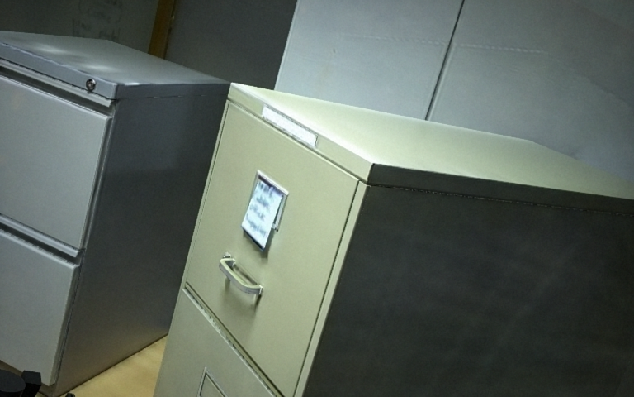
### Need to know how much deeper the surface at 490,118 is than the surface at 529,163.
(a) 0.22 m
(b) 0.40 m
b

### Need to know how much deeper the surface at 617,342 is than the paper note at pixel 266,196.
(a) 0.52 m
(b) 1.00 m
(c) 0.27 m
c

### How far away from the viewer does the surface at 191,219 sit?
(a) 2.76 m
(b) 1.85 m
b

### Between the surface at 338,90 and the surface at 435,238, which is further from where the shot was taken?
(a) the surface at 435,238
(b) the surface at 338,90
b

